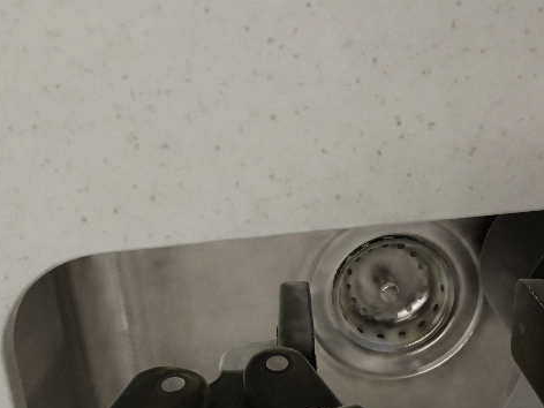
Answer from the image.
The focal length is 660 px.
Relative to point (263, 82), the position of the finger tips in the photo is lower.
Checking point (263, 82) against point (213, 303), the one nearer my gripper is point (263, 82).
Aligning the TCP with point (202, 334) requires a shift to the left.
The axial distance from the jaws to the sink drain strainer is 27 centimetres.
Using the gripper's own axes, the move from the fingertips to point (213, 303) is 8 centimetres left, 11 centimetres down and 23 centimetres forward.
